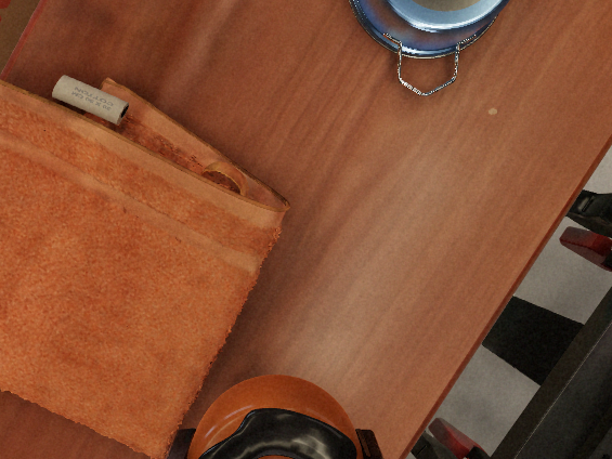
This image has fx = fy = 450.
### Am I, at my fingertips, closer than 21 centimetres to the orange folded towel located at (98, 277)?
Yep.

